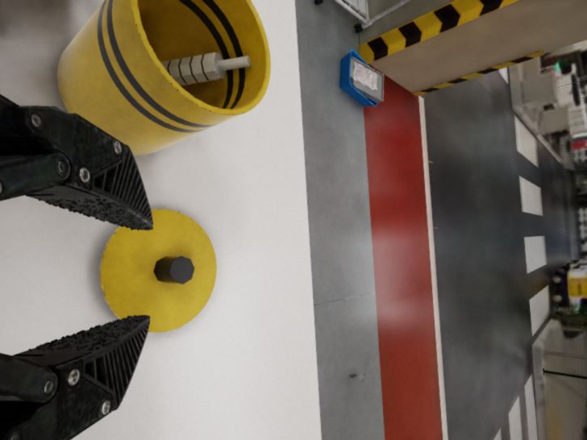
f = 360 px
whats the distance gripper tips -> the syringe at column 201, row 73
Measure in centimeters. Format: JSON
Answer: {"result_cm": 12.6}
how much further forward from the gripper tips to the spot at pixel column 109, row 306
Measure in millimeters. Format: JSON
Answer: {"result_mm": 41}
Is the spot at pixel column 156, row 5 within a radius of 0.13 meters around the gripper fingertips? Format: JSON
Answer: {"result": false}
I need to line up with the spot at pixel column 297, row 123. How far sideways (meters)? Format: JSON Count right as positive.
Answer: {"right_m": 0.075}
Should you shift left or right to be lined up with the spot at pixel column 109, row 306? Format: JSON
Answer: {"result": "left"}
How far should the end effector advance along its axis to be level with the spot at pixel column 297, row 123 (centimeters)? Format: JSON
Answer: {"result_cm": 18.8}
